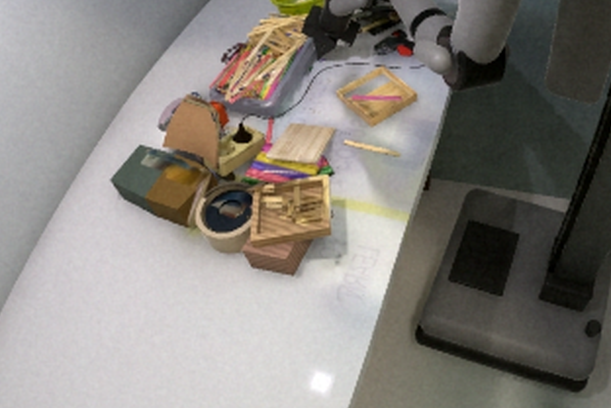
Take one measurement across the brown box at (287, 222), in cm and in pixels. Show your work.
Real size ≈ 13.7 cm
Endpoints: (283, 274), (292, 180)
Size in pixels = sqrt((292 - 283)^2 + (274 - 180)^2) = 94 px
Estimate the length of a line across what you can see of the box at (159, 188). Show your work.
Real size ≈ 10.9 cm
Endpoints: (148, 211), (178, 155)
Size in pixels = sqrt((178 - 148)^2 + (211 - 155)^2) = 64 px
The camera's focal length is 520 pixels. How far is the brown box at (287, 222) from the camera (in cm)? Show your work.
Depth = focal length * real size / size in pixels = 520 * 13.7 / 94 = 75.8 cm
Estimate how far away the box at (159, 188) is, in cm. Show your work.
Depth = focal length * real size / size in pixels = 520 * 10.9 / 64 = 88.6 cm
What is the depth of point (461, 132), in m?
1.53
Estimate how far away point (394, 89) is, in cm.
94.7
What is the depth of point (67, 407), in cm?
66.5
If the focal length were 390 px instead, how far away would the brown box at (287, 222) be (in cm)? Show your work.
Depth = focal length * real size / size in pixels = 390 * 13.7 / 94 = 56.8 cm
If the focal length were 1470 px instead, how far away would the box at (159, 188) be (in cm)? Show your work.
Depth = focal length * real size / size in pixels = 1470 * 10.9 / 64 = 250.4 cm
